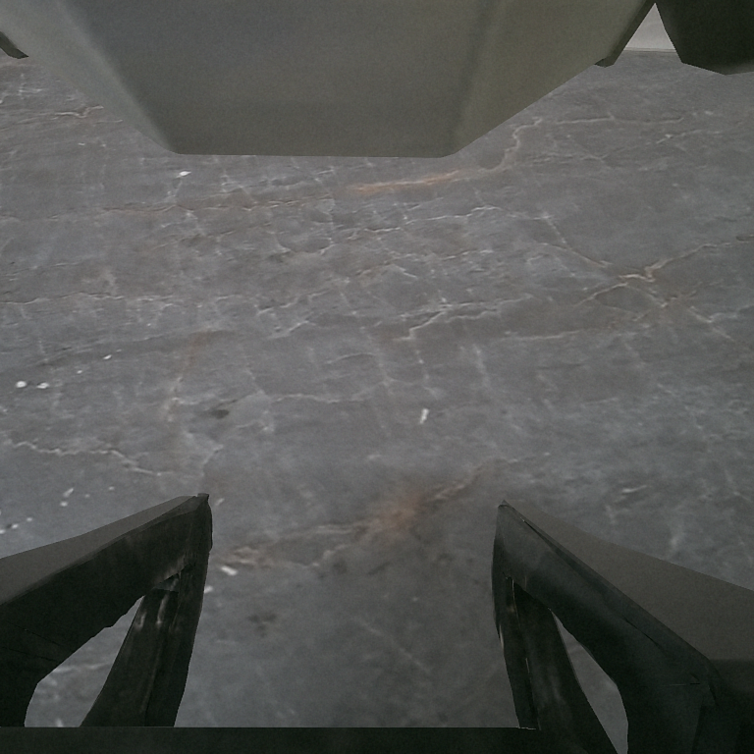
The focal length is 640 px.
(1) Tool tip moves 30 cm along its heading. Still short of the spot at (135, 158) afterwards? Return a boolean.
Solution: False
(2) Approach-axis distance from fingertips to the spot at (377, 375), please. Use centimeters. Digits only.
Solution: 10.9
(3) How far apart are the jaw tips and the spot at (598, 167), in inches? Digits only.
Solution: 10.5
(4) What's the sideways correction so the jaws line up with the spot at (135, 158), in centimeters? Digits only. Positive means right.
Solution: -11.2
